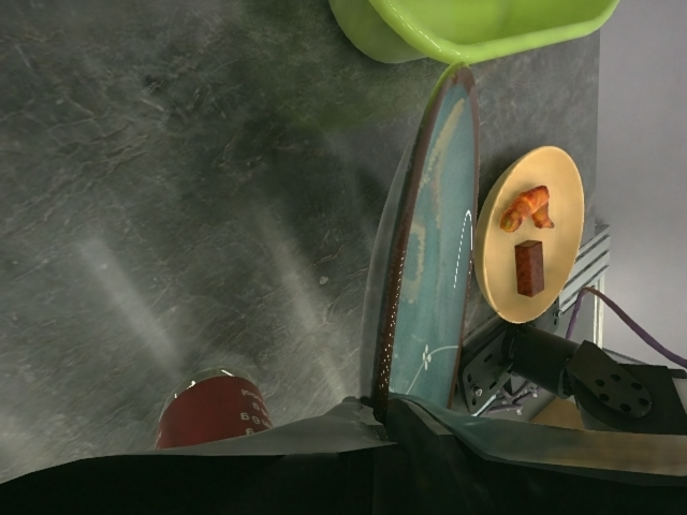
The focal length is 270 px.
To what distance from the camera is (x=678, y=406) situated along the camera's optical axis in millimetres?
214

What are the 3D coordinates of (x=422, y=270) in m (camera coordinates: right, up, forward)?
(0.047, -0.008, 0.161)

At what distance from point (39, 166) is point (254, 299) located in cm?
12.9

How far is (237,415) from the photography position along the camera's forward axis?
144mm

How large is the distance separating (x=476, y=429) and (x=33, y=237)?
0.202m

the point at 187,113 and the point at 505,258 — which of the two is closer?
the point at 187,113

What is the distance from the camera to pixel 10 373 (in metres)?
0.140

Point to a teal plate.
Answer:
(435, 309)

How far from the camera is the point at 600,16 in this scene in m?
0.198

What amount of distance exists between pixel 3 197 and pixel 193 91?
104 millimetres

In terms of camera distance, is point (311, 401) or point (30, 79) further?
point (311, 401)

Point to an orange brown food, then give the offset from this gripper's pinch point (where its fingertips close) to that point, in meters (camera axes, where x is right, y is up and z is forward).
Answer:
(529,205), offset (0.195, 0.092, 0.220)

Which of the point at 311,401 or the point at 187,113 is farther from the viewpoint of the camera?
the point at 311,401

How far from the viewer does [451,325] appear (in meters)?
0.223

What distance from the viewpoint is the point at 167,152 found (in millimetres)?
156

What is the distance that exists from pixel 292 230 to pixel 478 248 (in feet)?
0.615

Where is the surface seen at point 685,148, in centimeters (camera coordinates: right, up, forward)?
(45.4, 14.5, 36.1)

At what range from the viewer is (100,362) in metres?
0.158

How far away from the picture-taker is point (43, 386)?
0.148 metres
